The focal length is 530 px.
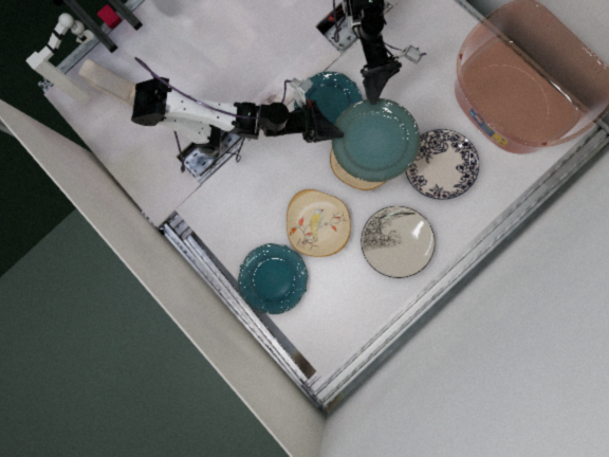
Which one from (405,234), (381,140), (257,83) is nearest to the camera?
(381,140)

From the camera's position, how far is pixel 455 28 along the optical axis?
1.687 metres

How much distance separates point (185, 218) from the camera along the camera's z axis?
5.491ft

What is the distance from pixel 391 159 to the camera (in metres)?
1.405

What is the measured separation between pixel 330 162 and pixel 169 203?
52.7 centimetres

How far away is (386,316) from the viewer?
157.9 centimetres

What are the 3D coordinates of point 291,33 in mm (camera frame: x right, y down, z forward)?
(-43, -635, 1727)

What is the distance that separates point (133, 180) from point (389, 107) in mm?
846

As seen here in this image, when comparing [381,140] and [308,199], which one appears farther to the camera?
[308,199]

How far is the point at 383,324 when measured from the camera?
5.233 feet

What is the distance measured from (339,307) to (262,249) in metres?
0.292

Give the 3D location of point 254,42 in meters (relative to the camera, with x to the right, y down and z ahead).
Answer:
(-0.165, -0.608, 1.734)

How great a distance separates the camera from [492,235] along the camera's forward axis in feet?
5.266

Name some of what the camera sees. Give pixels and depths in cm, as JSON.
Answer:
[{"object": "grey white plate", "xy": [403, 238], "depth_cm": 160.1}, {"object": "pink plastic bin", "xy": [543, 103], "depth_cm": 162.5}, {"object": "plain teal green plate", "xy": [393, 135], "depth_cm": 141.3}, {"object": "scalloped teal plate", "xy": [263, 285], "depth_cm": 161.6}, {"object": "cream bird plate", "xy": [320, 220], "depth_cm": 162.5}, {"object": "beige block", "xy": [114, 80], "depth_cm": 164.5}]

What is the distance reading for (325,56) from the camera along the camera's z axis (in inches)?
67.16

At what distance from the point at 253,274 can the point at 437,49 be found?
0.909 meters

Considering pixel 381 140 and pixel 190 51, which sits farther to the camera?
pixel 190 51

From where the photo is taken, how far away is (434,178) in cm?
161.7
